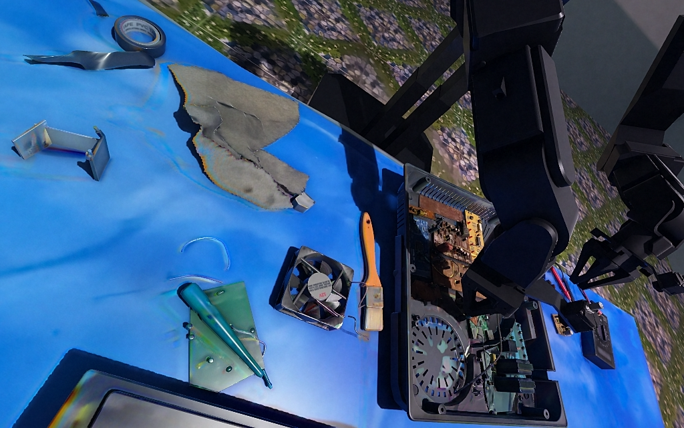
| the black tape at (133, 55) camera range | 38 cm. |
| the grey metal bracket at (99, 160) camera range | 30 cm. |
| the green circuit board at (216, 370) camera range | 30 cm. |
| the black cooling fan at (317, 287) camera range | 37 cm. |
